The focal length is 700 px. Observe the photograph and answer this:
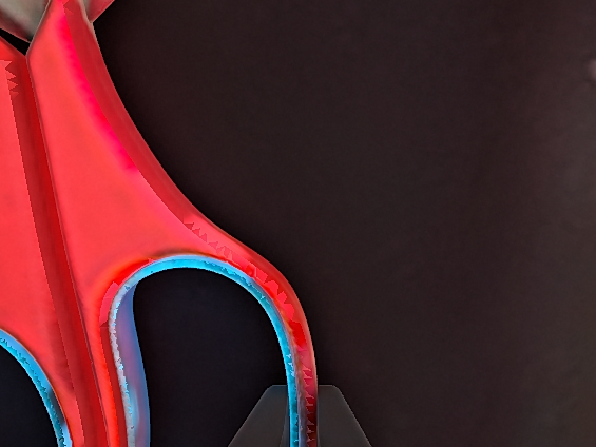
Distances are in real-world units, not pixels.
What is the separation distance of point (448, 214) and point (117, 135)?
0.179 feet

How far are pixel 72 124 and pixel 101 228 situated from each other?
0.050ft

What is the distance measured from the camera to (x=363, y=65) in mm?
111

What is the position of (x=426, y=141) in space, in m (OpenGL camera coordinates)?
(0.021, 0.013, -0.115)

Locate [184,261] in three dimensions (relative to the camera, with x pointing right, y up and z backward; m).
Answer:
(-0.017, -0.006, -0.102)

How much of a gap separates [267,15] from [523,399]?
7.7 centimetres

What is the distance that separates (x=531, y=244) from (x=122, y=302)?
0.216 feet

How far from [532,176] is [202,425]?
7.0cm

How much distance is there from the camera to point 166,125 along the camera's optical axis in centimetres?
11.4

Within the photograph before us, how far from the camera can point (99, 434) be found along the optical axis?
0.112 m

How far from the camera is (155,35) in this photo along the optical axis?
112 millimetres

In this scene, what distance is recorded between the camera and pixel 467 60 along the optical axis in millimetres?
113

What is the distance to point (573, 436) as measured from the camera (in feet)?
0.391

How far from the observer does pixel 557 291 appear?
115mm

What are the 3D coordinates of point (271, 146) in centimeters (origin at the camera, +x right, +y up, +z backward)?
(-0.4, 1.3, -11.4)

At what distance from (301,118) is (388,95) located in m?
0.015

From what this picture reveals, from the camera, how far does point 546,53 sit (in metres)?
0.109

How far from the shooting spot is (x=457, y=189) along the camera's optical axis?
116 millimetres

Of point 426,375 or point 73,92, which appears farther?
point 426,375
